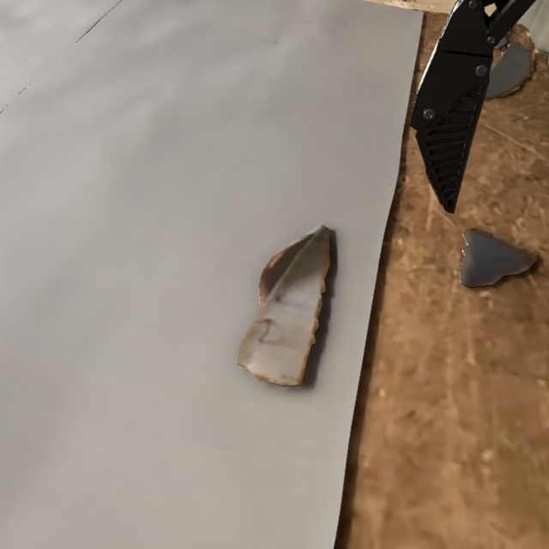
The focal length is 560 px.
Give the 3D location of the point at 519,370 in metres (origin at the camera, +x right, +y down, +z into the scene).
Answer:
(0.119, 0.046, 0.272)

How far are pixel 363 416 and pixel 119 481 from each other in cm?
10.9

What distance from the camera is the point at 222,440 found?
24.5 cm

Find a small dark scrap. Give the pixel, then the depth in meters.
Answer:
(488, 252), 0.324 meters

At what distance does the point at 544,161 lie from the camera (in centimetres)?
38.8

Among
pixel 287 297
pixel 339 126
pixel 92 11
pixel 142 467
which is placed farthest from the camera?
pixel 92 11

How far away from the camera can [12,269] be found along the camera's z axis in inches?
12.34

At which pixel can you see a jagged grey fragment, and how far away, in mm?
(280, 323), 284 mm

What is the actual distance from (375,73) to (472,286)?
0.785ft

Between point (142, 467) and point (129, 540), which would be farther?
point (142, 467)

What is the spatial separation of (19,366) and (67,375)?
24 mm

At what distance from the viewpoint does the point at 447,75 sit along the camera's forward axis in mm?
244

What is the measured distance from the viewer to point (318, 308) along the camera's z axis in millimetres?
291

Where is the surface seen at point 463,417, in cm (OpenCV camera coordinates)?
(8.6, 6.5, 25.5)

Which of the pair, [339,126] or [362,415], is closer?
[362,415]

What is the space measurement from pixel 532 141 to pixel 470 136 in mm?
182

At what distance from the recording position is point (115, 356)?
0.28m

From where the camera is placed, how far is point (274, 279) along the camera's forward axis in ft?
1.00

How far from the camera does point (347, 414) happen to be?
252 mm

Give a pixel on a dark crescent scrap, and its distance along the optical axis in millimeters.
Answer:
[517, 67], 477 millimeters
